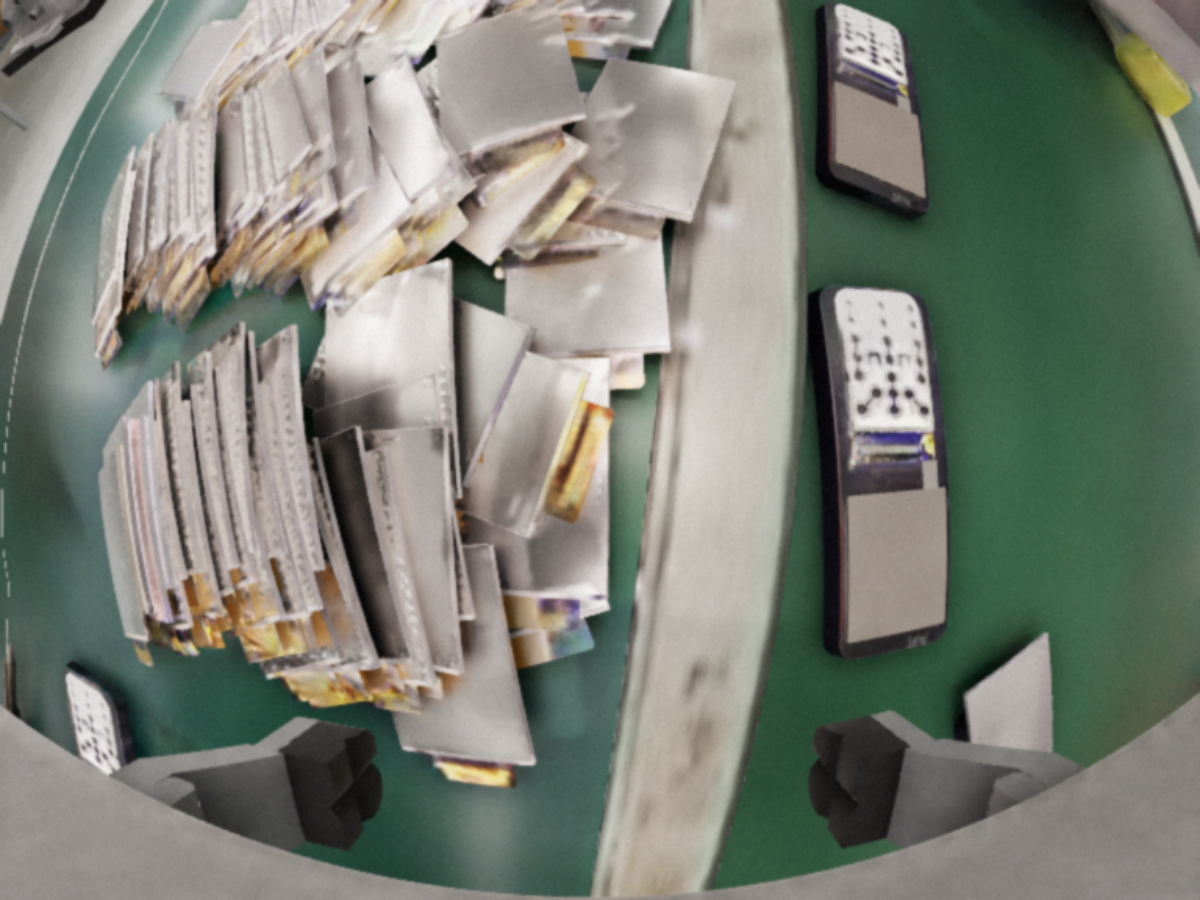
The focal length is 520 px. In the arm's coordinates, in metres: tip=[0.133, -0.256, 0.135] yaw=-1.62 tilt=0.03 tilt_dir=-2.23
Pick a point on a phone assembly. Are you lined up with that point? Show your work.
Phone assembly: pixel (864, 521)
Spot straight below the gripper: (591, 648)
Error right in the picture ~ 0.090 m
Error up in the picture ~ 0.037 m
Picture right, in the arm's axes = (cos(yaw), sin(yaw)) = (cos(-1.62), sin(-1.62)) = (-0.049, -0.999)
Picture up, in the arm's axes = (-sin(yaw), cos(yaw)) = (0.999, -0.049)
Move = error right * picture right + error up * picture up = 0.090 * (-0.049, -0.999) + 0.037 * (0.999, -0.049) = (0.033, -0.092) m
Goal = tip + move = (0.133, -0.256) + (0.033, -0.092) = (0.166, -0.348) m
Distance to move = sqrt(0.033**2 + (-0.092)**2) = 0.098 m
Lined up (within 0.02 m)? 0.098 >= 0.02, so no
